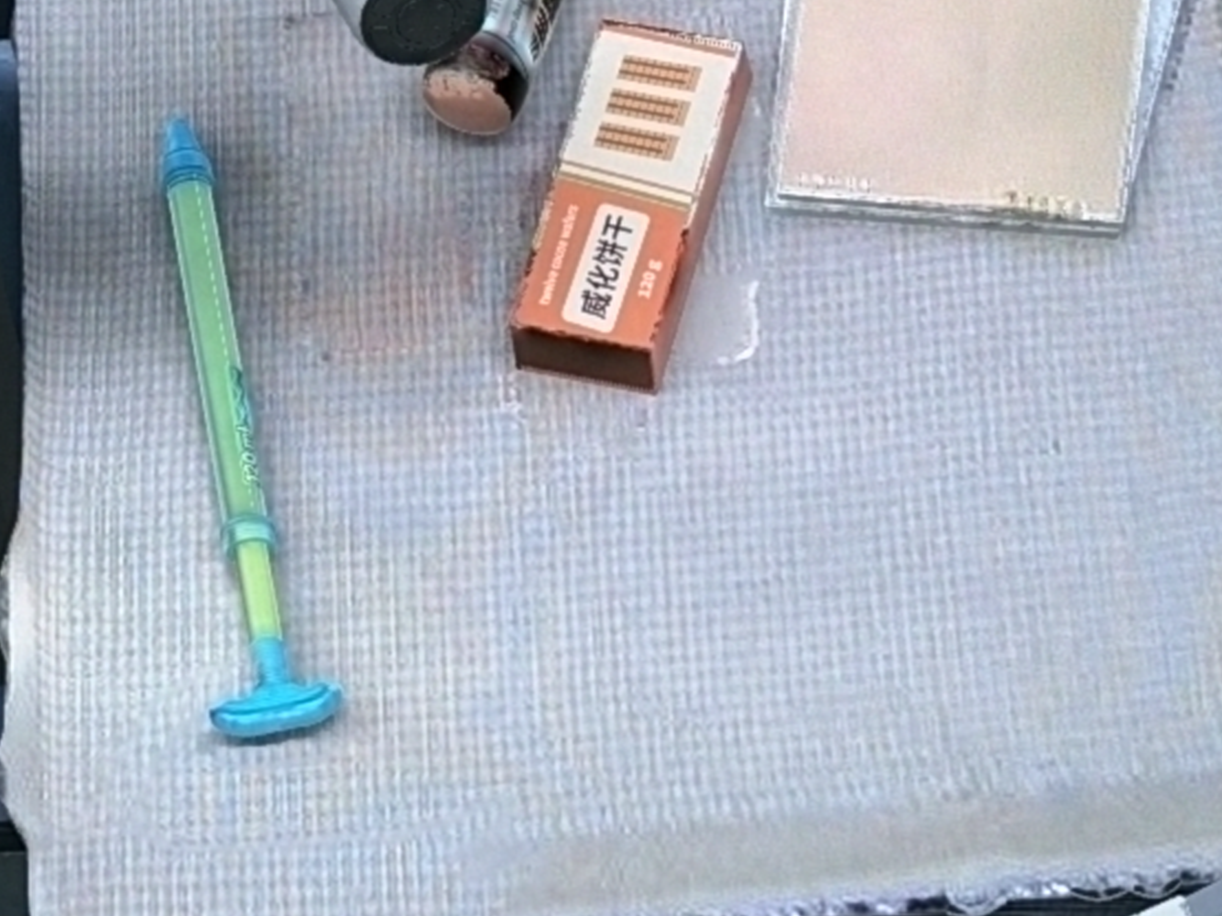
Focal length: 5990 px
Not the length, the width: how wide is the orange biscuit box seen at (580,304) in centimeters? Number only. 10
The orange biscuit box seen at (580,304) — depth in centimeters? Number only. 342
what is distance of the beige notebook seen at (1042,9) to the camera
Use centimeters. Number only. 354
